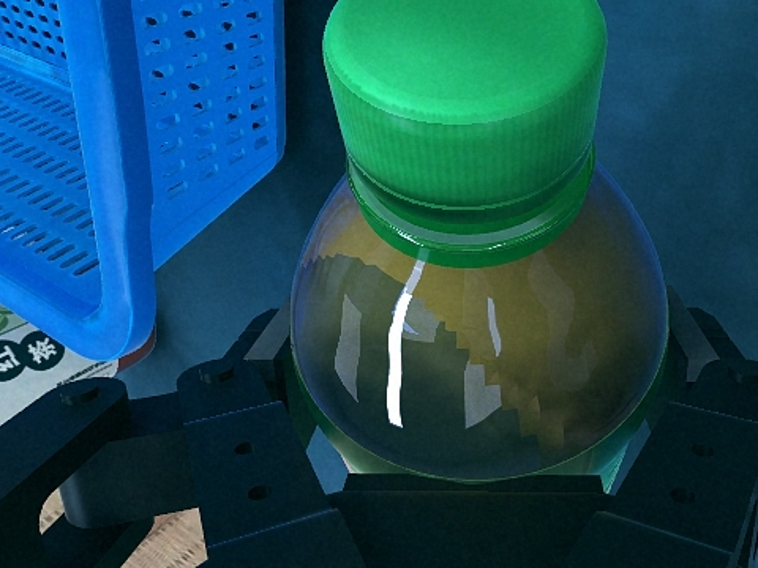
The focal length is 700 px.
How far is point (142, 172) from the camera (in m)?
0.19
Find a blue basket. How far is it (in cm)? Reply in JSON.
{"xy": [103, 76], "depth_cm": 17.1}
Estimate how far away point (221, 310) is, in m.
0.37
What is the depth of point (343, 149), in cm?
27.9
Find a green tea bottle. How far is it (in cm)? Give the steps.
Location: (575, 401)
Opposite edges: (290, 295), (669, 320)
Size in pixels = sqrt((669 - 290)**2 + (320 - 295)**2) = 380 px
True size ~ 5.8 cm
Depth = focal length * true size / size in pixels = 700 * 5.8 / 380 = 10.7 cm
